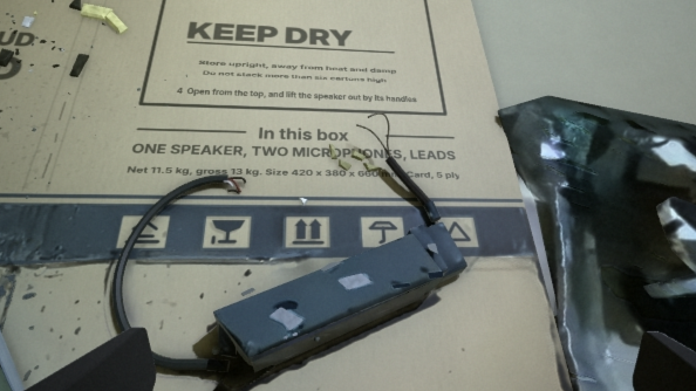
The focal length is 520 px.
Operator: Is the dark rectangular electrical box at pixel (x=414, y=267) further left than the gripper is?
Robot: no
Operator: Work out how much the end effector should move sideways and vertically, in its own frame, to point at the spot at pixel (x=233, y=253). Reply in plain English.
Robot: In the tool frame, pointing the fingers straight at the spot at pixel (x=233, y=253) calls for a shift of 148 mm left and 227 mm down.
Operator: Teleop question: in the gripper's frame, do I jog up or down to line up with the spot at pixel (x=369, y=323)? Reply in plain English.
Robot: For pointing at the spot at pixel (x=369, y=323), the required vertical shift in gripper coordinates is down.
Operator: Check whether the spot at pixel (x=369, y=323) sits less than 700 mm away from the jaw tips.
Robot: yes
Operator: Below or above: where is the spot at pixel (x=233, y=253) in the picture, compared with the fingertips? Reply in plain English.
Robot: In the picture, the spot at pixel (x=233, y=253) is above the fingertips.
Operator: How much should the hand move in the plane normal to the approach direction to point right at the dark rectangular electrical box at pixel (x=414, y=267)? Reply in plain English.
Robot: Aligning the claw with the dark rectangular electrical box at pixel (x=414, y=267) in the gripper frame takes 31 mm right and 222 mm down.
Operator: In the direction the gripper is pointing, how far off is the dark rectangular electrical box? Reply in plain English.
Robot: In the pointing direction, the distance still to close between the jaws and the dark rectangular electrical box is 330 mm.
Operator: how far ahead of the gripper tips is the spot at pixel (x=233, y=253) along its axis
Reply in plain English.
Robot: The fingertips would draw even with the spot at pixel (x=233, y=253) after a forward move of 353 mm.
